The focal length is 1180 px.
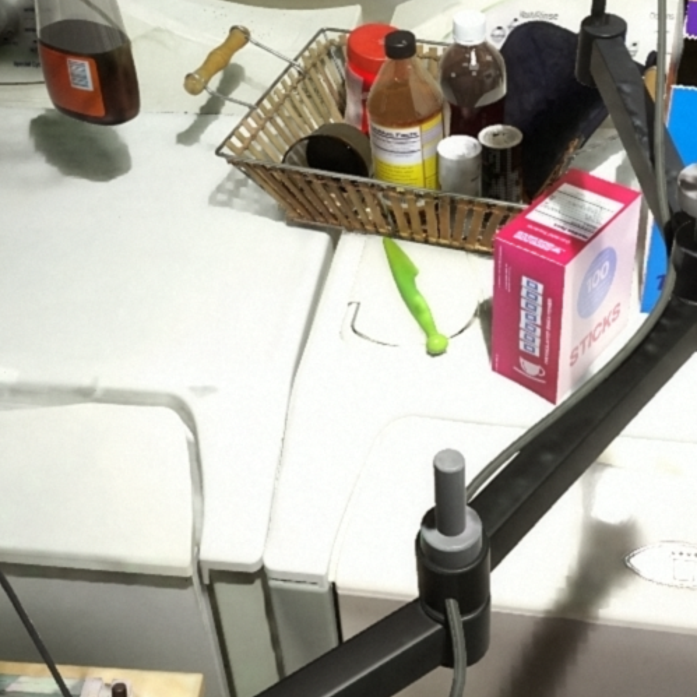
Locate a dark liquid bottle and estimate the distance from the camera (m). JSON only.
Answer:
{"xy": [99, 56], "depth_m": 1.071}

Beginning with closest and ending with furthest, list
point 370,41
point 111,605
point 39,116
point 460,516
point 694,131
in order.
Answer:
point 460,516
point 694,131
point 111,605
point 370,41
point 39,116

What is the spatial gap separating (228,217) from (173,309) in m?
0.15

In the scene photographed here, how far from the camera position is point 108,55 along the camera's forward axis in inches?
42.23

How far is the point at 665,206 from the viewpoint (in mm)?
610

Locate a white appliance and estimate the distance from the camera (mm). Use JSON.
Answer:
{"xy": [395, 319], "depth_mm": 1059}

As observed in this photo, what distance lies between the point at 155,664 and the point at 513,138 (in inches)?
23.38

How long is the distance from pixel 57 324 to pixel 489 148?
1.415ft

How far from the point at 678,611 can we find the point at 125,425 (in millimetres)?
486

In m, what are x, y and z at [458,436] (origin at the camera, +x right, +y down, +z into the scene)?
(0.092, 0.073, 0.986)

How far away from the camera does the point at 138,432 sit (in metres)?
1.03

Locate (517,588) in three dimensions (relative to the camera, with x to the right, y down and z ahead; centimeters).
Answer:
(13.5, 19.1, 94.5)

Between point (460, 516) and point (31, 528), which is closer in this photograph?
point (460, 516)

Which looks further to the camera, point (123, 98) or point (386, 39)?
point (123, 98)

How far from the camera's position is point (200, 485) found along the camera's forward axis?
1042 mm

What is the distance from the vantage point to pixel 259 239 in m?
1.18

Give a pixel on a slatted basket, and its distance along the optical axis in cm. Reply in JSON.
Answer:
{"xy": [421, 229], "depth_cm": 110.9}

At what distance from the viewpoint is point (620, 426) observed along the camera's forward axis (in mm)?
569

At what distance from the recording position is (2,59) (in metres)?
1.37

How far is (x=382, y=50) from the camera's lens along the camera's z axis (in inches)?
45.30
